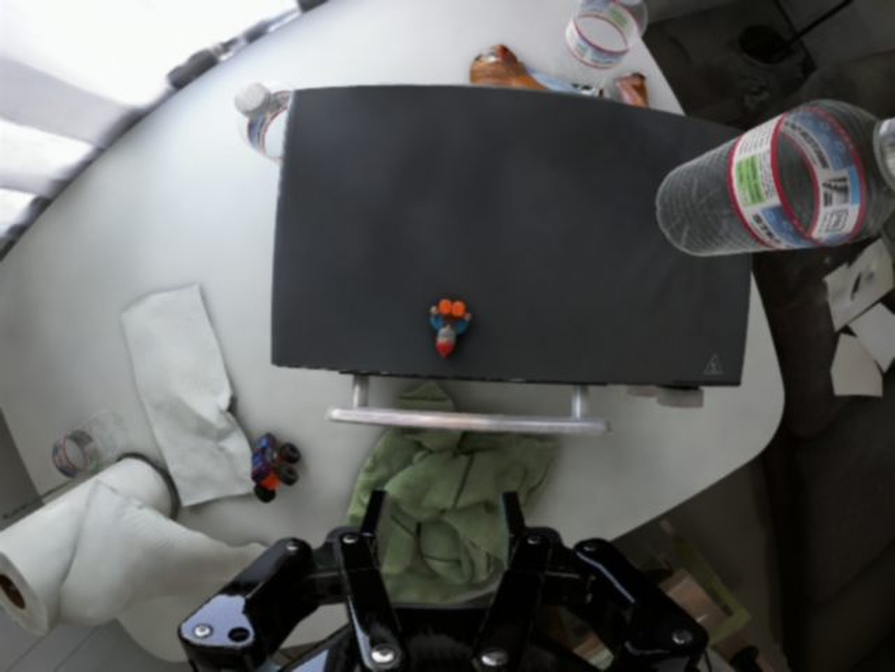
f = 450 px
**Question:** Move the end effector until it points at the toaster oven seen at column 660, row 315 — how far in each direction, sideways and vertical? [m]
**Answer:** right by 0.149, then up by 0.074

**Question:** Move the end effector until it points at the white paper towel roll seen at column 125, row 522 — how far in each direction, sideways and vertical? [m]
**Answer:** left by 0.359, then down by 0.160

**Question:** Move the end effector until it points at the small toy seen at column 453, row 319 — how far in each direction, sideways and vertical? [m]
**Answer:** right by 0.005, then up by 0.071

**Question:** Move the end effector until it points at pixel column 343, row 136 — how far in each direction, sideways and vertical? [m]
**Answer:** left by 0.070, then up by 0.195

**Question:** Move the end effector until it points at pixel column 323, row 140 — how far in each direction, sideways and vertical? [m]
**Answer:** left by 0.083, then up by 0.193

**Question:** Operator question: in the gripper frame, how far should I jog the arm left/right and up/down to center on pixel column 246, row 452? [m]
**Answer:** left by 0.246, then down by 0.113

